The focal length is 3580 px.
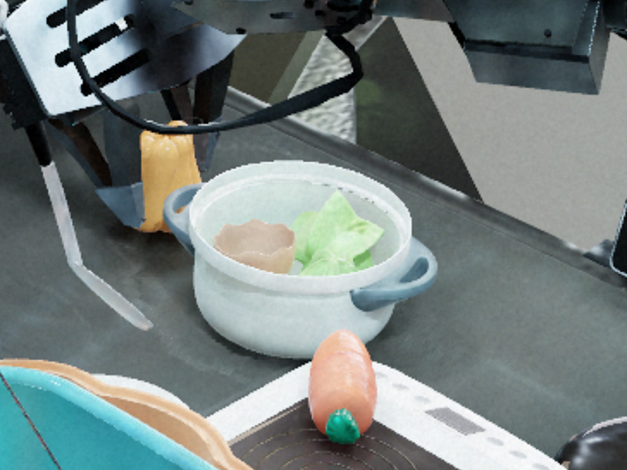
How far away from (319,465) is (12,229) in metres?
0.299

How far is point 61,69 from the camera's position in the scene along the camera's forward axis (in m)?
1.364

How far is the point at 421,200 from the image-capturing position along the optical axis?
1978mm

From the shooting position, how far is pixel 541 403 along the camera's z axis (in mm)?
1820

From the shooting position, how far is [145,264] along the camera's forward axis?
6.259 feet

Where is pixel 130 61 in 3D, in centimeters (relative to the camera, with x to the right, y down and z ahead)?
(-7.1, -6.8, 139.3)

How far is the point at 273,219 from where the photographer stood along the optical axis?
1906 mm

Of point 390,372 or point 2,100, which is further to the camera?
point 390,372

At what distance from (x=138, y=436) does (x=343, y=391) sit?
0.173 m

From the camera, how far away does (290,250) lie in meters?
1.841

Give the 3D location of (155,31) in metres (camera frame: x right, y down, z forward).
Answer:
(-0.061, -0.079, 1.396)

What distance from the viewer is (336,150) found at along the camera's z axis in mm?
2021

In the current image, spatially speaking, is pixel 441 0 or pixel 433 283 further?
pixel 433 283

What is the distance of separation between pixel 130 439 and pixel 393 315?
13.50 inches

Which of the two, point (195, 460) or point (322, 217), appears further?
point (322, 217)

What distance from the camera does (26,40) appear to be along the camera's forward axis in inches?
53.42

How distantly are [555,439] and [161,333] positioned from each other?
214 millimetres
